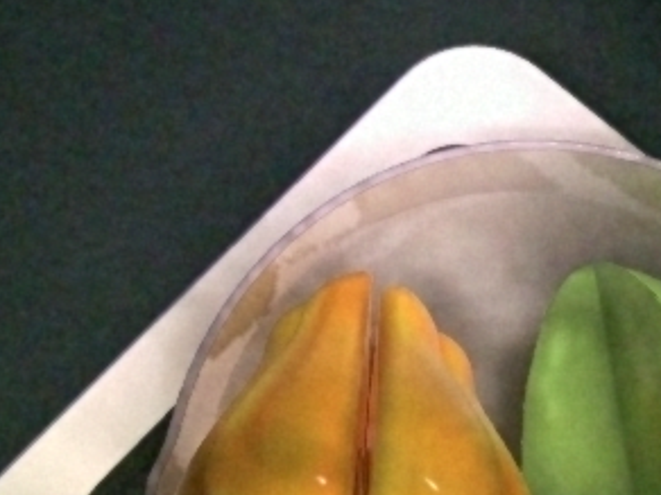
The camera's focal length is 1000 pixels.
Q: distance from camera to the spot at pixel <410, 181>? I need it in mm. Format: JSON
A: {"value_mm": 165}
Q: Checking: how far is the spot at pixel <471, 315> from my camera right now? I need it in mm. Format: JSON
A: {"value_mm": 187}
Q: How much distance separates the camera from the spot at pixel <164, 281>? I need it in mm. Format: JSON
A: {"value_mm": 228}
